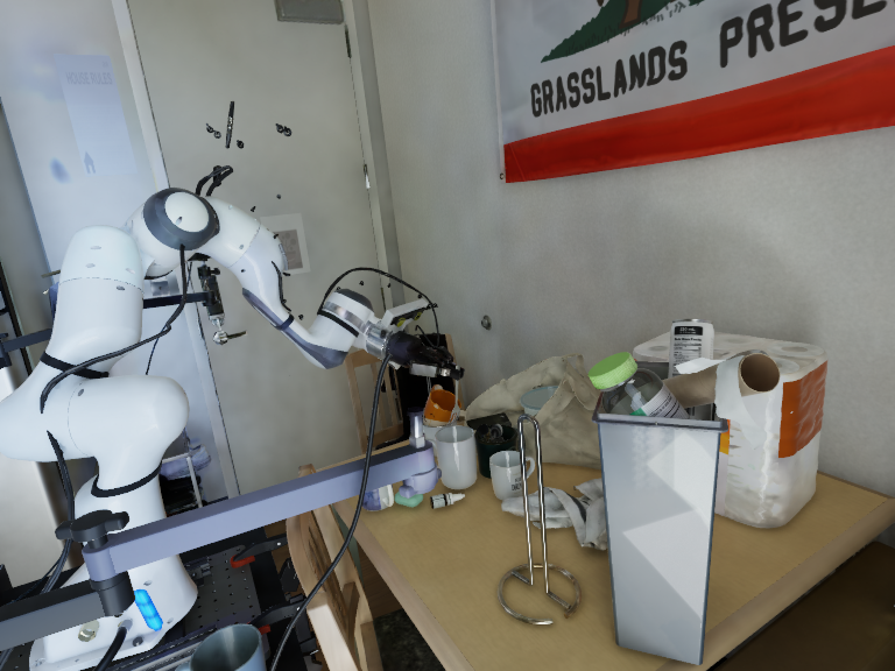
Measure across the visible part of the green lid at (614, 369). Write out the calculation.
Real span ≈ 5.7 cm
Edges: (592, 381), (634, 360)
Span in pixels = sqrt((634 - 592)^2 + (381 - 360)^2) = 47 px
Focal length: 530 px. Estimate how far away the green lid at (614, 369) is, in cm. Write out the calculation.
Distance from the camera = focal length * real span / span in pixels = 530 * 5.7 / 47 = 64.3 cm
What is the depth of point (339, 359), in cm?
112.7
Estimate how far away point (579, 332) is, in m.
1.71
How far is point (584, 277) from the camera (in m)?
1.64
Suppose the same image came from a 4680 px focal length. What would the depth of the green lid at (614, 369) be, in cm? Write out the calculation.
Distance from the camera = focal length * real span / span in pixels = 4680 * 5.7 / 47 = 567.6 cm
